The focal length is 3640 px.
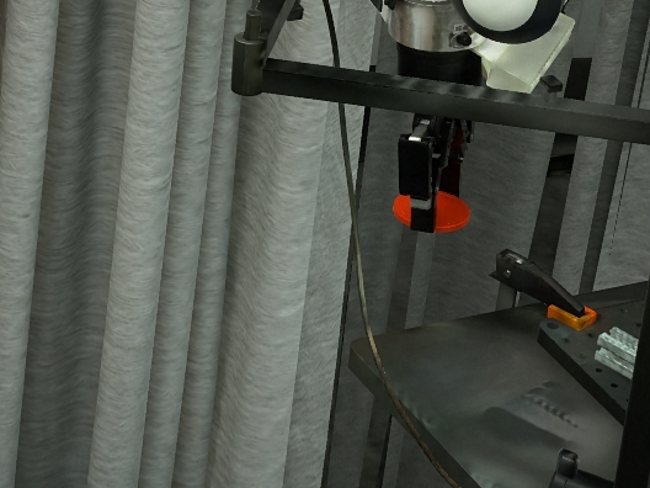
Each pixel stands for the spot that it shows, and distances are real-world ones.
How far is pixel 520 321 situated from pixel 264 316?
1.553 feet

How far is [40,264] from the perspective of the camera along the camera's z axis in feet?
11.962

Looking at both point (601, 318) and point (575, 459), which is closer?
point (575, 459)

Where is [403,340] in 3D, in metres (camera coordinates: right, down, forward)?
(0.069, 0.086, 3.221)

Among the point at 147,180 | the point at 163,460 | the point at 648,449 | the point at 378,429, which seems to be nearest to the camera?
the point at 648,449

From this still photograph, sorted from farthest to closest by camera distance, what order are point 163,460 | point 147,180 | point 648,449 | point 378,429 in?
point 378,429 → point 163,460 → point 147,180 → point 648,449

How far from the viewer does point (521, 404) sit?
3155 mm

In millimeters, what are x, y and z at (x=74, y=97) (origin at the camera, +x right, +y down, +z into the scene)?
(-244, -142, 3543)

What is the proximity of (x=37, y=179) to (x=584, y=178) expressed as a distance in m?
0.694

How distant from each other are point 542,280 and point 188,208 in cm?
48.0

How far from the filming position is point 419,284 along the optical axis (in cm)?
391.9

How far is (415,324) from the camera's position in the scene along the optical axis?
394.8cm

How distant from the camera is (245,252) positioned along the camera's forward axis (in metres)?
3.707

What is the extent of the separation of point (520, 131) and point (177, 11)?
0.574 metres

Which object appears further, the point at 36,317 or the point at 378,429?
the point at 378,429

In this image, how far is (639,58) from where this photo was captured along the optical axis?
155.57 inches

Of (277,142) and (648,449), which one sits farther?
(277,142)

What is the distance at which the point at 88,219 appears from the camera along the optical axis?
3659mm

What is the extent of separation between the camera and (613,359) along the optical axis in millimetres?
3193

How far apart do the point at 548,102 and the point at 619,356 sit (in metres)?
0.451

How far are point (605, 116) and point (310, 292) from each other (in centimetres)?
97.4

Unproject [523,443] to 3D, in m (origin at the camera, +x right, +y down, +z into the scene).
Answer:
(0.170, 0.170, 3.104)

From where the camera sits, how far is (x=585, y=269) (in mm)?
4093
